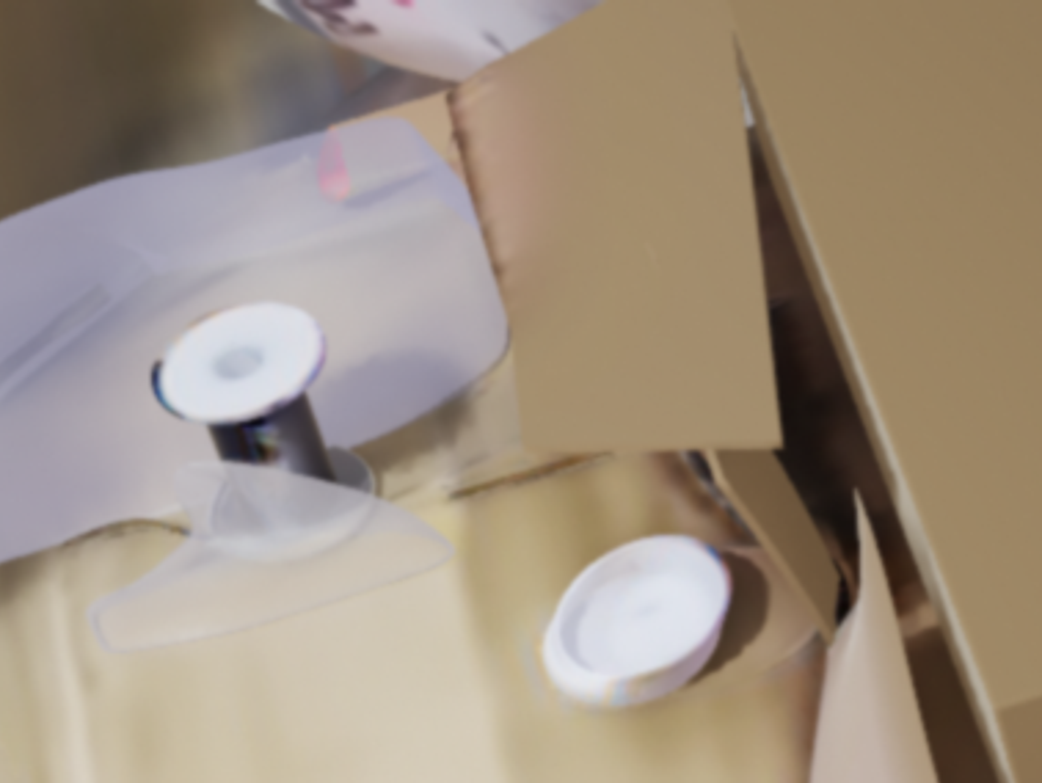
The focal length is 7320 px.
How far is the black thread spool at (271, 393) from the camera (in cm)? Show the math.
Actual size ≈ 5.6 cm
Edges: (255, 465), (292, 306)
Apparent size = √((292 - 255)² + (465 - 306)²) = 163 px
Distance from the camera = focal length × actual size / apparent size = 7320 × 5.6 / 163 = 251.5 cm
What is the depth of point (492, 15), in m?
2.554
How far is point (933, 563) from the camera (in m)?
2.248
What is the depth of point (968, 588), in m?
2.206
